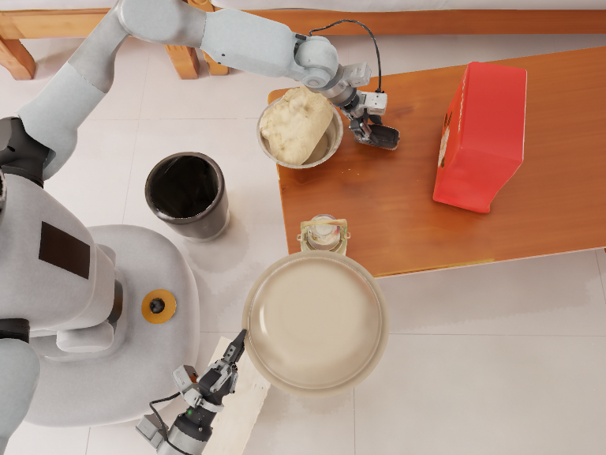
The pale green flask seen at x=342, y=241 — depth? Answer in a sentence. Relative to the camera, the pale green flask seen at x=342, y=241 sits at a depth of 1118mm.
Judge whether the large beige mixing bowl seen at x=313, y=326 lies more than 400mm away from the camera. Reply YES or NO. YES
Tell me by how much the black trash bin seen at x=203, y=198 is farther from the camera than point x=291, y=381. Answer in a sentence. The front-to-back separation from point x=291, y=381 back to the black trash bin seen at x=203, y=198 is 906mm.
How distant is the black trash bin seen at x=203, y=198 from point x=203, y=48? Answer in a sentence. Between point x=203, y=48 and the black trash bin seen at x=203, y=198, the distance is 821mm.
